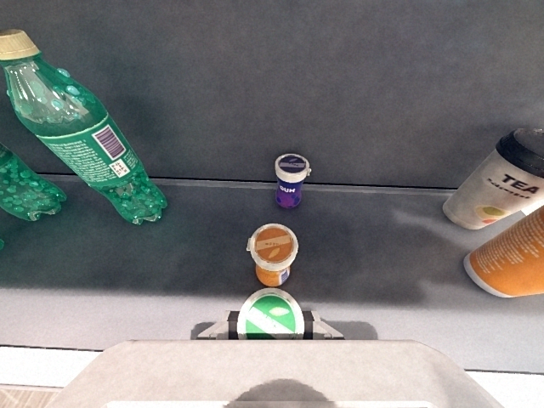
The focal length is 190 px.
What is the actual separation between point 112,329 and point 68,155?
0.655ft

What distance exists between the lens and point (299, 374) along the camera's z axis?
3.70 inches

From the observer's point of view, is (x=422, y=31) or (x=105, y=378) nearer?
(x=105, y=378)

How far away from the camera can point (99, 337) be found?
0.214 metres

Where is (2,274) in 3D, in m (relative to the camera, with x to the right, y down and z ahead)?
(-0.370, 0.096, 0.256)

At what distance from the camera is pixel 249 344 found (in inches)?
4.43

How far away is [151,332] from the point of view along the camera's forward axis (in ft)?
0.713

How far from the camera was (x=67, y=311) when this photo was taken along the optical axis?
230 millimetres

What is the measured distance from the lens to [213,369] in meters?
0.097

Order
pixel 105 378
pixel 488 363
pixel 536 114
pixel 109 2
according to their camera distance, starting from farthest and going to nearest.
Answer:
pixel 536 114
pixel 488 363
pixel 109 2
pixel 105 378

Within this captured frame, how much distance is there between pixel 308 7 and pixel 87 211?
0.431 metres

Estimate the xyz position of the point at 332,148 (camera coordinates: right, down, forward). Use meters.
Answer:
(0.096, -0.088, 0.296)

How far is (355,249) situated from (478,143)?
0.242 metres

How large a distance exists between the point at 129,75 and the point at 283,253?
11.04 inches

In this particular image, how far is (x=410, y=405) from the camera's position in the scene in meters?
0.081

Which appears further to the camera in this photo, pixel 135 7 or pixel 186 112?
pixel 186 112

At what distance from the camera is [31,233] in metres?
0.296

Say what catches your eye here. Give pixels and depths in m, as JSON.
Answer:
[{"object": "purple blue gum jar", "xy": [294, 178], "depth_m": 0.267}, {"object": "drink cup", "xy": [503, 186], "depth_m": 0.244}, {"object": "orange gum jar", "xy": [269, 238], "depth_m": 0.202}, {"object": "green soda bottle", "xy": [78, 112], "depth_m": 0.176}]
